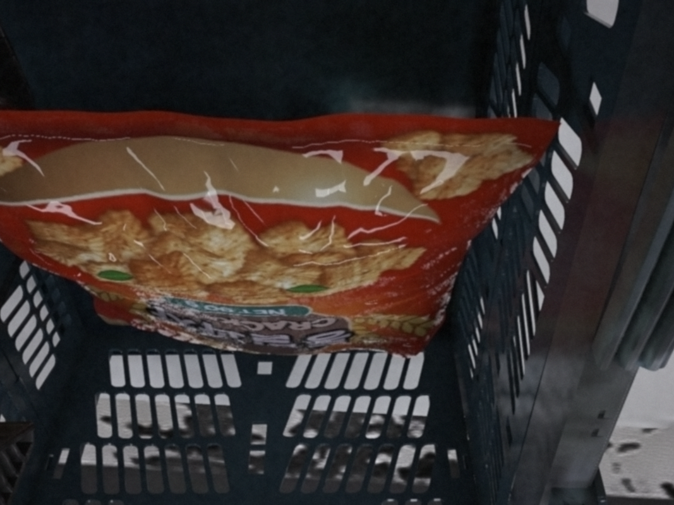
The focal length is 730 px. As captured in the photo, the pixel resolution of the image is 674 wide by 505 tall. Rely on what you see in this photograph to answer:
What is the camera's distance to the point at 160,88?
27.4 cm

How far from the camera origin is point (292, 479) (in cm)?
192.9

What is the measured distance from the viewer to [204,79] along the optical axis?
0.272 meters

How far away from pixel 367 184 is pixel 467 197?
0.025 metres

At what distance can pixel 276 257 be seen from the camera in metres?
0.196

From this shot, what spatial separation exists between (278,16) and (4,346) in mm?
163

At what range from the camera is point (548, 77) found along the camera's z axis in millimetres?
188

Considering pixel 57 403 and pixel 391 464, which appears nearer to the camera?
pixel 391 464

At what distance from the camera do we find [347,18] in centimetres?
25.5

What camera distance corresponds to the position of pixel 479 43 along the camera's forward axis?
26.1cm

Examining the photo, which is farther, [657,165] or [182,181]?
[182,181]

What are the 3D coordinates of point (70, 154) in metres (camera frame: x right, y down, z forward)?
(-0.063, -0.023, 0.174)

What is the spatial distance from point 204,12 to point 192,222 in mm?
103

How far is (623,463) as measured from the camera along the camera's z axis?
1.850 m

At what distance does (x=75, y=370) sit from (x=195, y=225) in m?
0.198

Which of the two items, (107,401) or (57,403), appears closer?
(57,403)

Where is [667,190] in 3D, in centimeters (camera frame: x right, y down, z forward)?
(4.6, -0.9, 10.2)
